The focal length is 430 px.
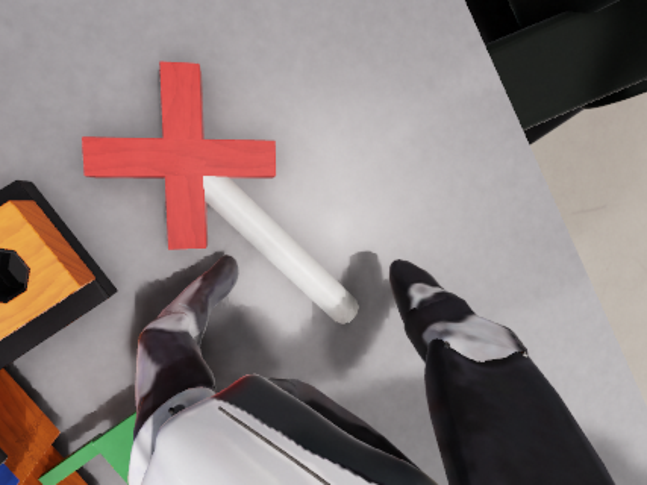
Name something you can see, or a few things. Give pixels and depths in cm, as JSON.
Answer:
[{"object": "cross", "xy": [185, 176], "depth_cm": 14.9}]

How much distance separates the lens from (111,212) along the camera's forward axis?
157mm

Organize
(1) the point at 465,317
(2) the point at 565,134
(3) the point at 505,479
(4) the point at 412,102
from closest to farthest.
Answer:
(3) the point at 505,479, (1) the point at 465,317, (4) the point at 412,102, (2) the point at 565,134

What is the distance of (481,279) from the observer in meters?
0.191

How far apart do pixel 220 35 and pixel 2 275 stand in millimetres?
112

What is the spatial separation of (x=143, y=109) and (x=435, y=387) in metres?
0.135

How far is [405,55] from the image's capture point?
17.4 cm

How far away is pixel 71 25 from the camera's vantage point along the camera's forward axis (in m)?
0.149

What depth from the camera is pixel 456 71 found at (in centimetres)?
17.9

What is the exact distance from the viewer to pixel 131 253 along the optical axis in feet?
0.523

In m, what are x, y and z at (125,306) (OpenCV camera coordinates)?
(-0.074, 0.024, 0.161)

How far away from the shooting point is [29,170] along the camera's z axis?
150mm

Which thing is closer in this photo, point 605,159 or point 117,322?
point 117,322

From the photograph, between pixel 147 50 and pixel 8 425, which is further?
pixel 147 50

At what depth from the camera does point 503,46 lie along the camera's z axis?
0.387 metres

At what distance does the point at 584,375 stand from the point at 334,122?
170 millimetres

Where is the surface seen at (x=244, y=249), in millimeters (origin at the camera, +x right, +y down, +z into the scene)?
(-31, 3, 168)

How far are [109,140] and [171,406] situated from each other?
0.096 m
